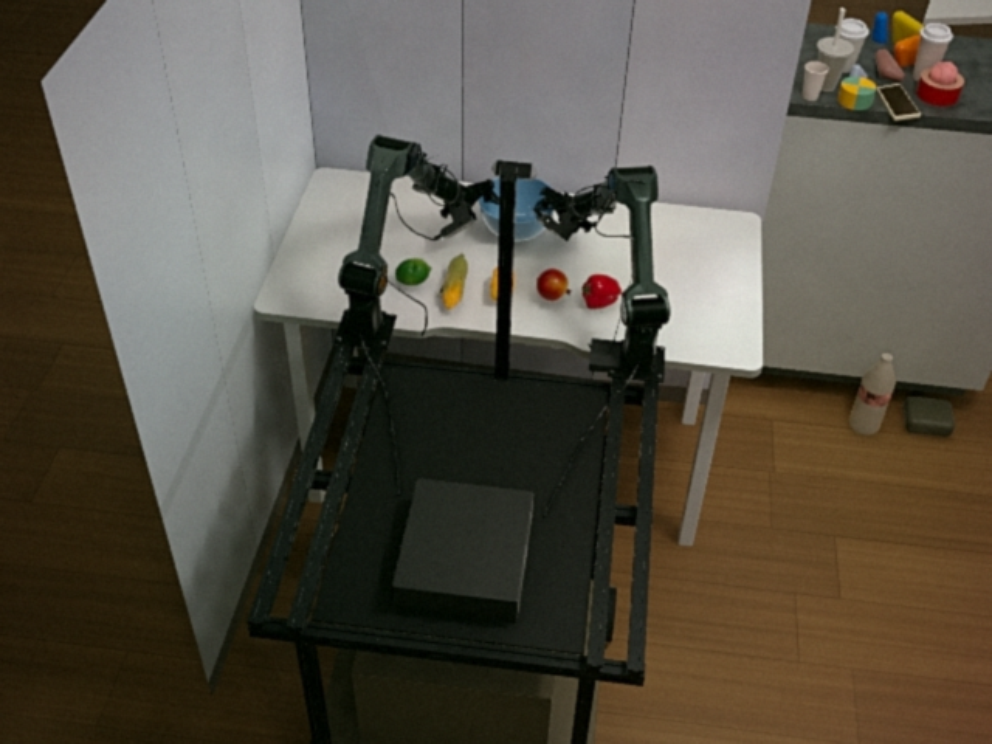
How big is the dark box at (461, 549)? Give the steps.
Actual span ≈ 22.9 cm
Endpoints: (403, 542), (525, 557)
Span in pixels = √((525 - 403)² + (557 - 542)²) = 123 px
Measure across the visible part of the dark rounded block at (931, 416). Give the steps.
Actual span ≈ 14.6 cm
Endpoints: (903, 414), (954, 419)
Span in pixels = √((954 - 903)² + (419 - 414)²) = 51 px
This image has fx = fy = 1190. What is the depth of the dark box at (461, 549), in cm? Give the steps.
Depth = focal length · actual span / span in pixels = 1190 · 22.9 / 123 = 221.6 cm
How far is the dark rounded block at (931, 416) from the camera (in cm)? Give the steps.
Depth = focal length · actual span / span in pixels = 1190 · 14.6 / 51 = 340.7 cm
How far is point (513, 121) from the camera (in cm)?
305.7
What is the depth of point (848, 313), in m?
3.412
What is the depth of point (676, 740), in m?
2.870
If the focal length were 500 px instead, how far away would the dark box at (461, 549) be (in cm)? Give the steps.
Depth = focal length · actual span / span in pixels = 500 · 22.9 / 123 = 93.1 cm
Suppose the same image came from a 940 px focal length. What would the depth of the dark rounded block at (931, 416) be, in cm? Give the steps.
Depth = focal length · actual span / span in pixels = 940 · 14.6 / 51 = 269.1 cm
